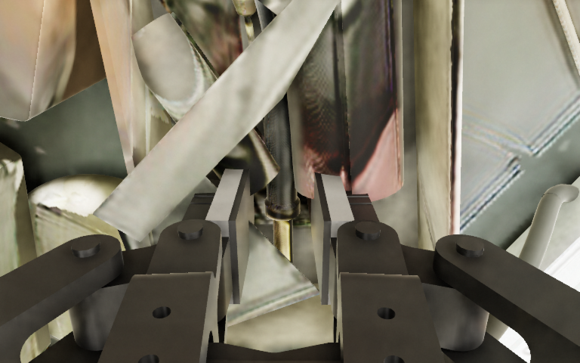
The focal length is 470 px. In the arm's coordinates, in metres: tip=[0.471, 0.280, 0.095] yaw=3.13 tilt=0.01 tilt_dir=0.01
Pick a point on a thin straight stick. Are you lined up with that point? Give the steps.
Thin straight stick: at (569, 29)
Going straight down, the gripper lands at: (282, 194)
Gap right in the picture ≈ 0.092 m
Gap up in the picture ≈ 0.043 m
Picture right, in the arm's axes = (cos(yaw), sin(yaw)) = (cos(3.13), sin(3.13)) = (-1.000, 0.012)
Picture up, in the arm's axes = (-sin(yaw), cos(yaw)) = (-0.012, -1.000)
Move = gap right × picture right + gap up × picture up = 0.092 × (-1.000, 0.012) + 0.043 × (-0.012, -1.000) = (-0.093, -0.042) m
Target = tip + move = (0.471, 0.280) + (-0.093, -0.042) = (0.378, 0.238) m
Distance to move = √((-0.093)² + (-0.042)²) = 0.102 m
Lined up (within 0.02 m)? 0.102 ≥ 0.02, so no
